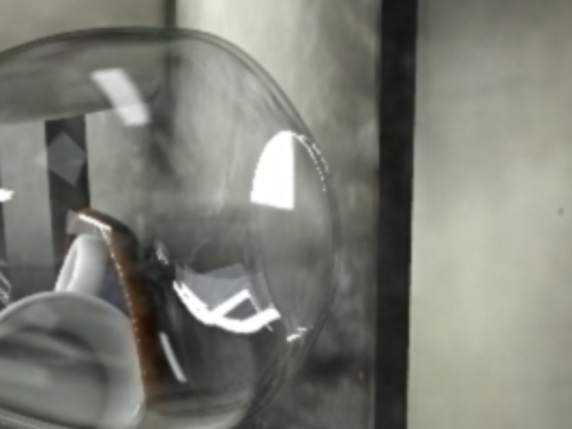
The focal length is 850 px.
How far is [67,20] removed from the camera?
0.356 m

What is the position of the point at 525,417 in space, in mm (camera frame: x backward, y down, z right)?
(-263, 66, 78)

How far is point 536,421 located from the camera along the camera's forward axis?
0.265 metres

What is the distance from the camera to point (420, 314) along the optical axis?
0.805 ft

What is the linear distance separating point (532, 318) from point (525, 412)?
0.032 meters

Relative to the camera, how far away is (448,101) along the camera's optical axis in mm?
241

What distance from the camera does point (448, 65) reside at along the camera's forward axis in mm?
240

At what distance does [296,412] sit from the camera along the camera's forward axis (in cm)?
28.7

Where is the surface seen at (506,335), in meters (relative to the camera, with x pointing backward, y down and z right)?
(-0.256, 0.038, 0.069)

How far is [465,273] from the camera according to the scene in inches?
9.79

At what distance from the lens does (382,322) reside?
0.775 ft

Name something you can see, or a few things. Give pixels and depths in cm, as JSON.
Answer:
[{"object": "clear glass bowl", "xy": [208, 239], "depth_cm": 20.3}]

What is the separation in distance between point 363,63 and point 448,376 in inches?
3.76
